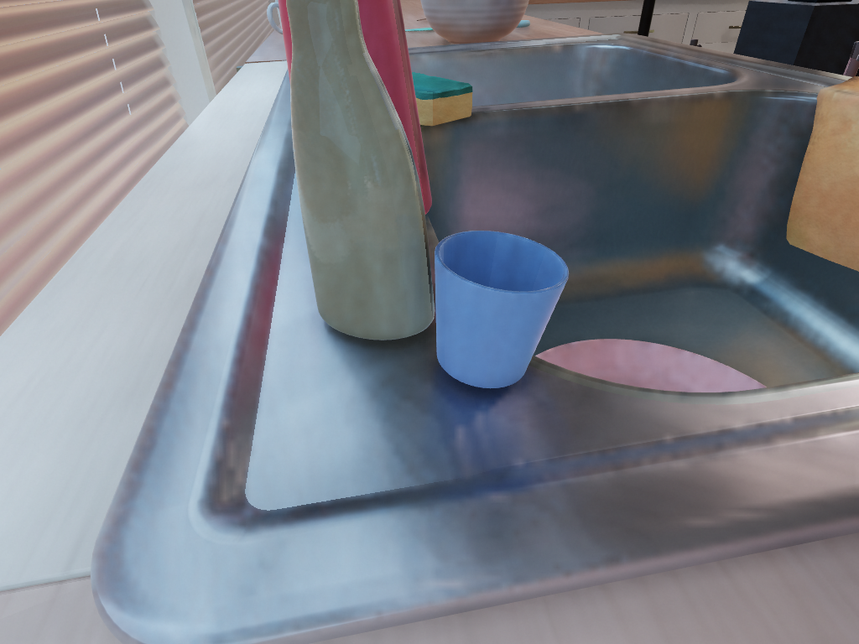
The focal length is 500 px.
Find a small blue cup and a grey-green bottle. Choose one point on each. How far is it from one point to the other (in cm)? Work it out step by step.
Small blue cup: at (481, 276), depth ~ 16.2 cm
Grey-green bottle: at (369, 294), depth ~ 15.9 cm
Offset across the image ~ 3.7 cm
Depth offset = 16.2 - 15.9 = 0.3 cm
Straight-line distance = sqrt(offset across the image**2 + depth offset**2) = sqrt(3.7**2 + 0.3**2) = 3.7 cm
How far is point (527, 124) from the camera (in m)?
0.45
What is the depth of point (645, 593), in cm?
10.2
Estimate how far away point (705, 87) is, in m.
0.48
